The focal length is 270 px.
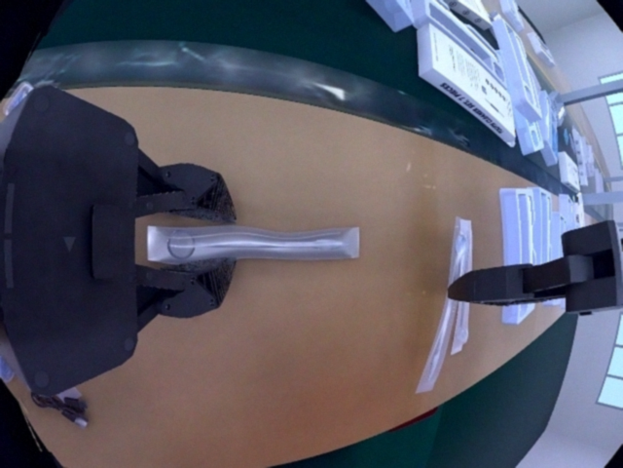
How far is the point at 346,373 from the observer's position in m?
0.25

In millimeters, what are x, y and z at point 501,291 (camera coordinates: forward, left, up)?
(172, -148, -44)

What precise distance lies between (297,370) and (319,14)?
15.34 inches

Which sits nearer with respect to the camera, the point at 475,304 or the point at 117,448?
the point at 117,448

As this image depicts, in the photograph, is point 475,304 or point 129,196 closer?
point 129,196

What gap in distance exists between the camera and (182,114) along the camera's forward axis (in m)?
0.19

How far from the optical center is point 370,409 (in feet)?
0.88

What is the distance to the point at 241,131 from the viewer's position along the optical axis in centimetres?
21.4

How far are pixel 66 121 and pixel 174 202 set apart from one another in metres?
0.07

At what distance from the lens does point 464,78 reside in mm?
313

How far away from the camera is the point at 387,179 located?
274mm

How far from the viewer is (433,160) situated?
30.6cm

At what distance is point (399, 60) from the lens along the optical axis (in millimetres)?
297

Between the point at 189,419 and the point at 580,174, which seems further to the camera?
the point at 580,174

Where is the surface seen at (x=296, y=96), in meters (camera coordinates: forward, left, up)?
(0.233, 0.014, 0.130)

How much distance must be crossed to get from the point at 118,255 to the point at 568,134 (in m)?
1.38

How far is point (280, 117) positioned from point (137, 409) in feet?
0.96
